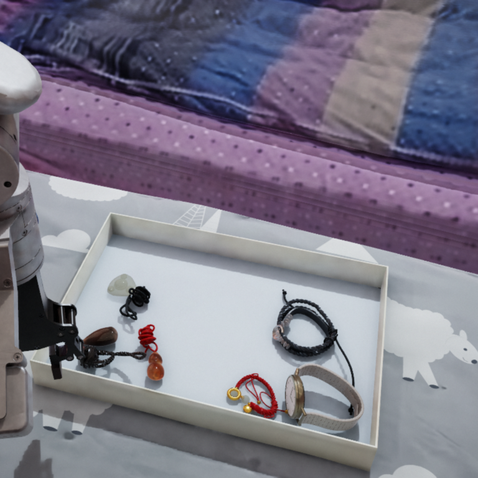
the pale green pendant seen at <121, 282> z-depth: 0.771 meters
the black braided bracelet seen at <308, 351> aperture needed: 0.063 meters
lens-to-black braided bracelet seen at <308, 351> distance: 0.706 meters
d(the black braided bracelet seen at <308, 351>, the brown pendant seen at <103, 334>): 0.214 meters
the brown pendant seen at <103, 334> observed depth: 0.711 meters
